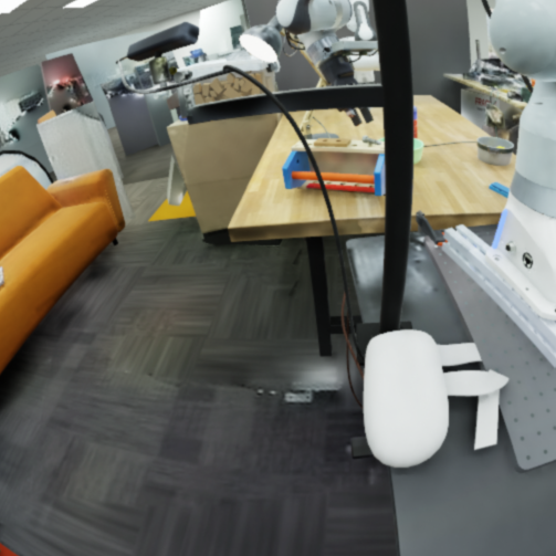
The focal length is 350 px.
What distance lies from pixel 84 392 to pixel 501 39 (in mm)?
1814

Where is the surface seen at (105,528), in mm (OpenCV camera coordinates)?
(-592, 895, 894)

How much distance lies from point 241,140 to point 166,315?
100.3 cm

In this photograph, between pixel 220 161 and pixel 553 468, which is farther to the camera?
pixel 220 161

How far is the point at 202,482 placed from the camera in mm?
1041

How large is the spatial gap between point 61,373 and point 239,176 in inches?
56.67

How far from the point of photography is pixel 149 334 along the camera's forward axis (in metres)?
1.670

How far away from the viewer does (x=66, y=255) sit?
189.8 centimetres

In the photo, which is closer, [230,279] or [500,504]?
[500,504]

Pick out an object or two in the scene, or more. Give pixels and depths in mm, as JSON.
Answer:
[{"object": "desk lamp", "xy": [266, 39], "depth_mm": 922}, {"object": "white rounded capsule", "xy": [408, 362], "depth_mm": 353}, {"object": "grey pot", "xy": [484, 147], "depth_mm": 880}]

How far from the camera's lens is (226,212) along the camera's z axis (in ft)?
6.677

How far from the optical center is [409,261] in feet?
1.967

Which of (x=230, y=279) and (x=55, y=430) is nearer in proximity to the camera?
(x=55, y=430)

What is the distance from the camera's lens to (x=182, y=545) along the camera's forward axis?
2.811 feet

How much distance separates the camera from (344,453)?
3.491 ft

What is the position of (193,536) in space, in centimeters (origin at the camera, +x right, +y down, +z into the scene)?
(-25.9, 83.8, 88.2)

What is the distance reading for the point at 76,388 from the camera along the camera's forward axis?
142.8 centimetres

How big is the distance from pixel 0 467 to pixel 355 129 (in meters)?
2.195
